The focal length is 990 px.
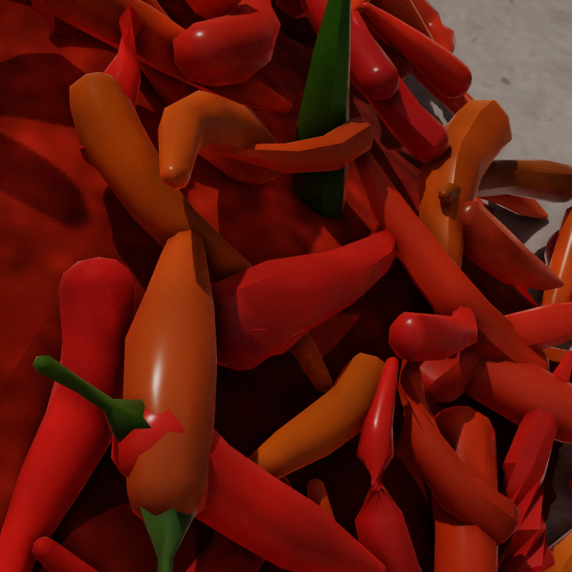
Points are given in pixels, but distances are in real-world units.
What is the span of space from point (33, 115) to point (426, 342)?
0.502 feet

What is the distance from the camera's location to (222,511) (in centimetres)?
25.1

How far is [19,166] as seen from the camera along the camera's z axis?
0.322 meters

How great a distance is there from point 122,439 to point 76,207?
4.30 inches

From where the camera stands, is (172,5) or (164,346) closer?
(164,346)

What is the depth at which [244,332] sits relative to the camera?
0.284 metres

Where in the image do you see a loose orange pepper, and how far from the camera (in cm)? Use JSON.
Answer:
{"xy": [167, 310], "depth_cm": 26.4}

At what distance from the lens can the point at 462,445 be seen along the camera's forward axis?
338 millimetres

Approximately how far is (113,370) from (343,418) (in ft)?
0.240

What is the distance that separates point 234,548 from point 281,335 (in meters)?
0.063

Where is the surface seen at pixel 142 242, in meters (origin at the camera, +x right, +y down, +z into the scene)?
(-0.048, -0.015, 0.331)

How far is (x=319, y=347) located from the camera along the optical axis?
0.348 metres

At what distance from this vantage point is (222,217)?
0.354 metres

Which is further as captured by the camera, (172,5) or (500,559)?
(172,5)

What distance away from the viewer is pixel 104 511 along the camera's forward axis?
273mm

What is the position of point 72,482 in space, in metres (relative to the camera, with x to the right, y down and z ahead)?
(-0.057, 0.053, 0.264)

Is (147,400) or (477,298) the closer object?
(147,400)

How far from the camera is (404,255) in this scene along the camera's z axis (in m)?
0.366
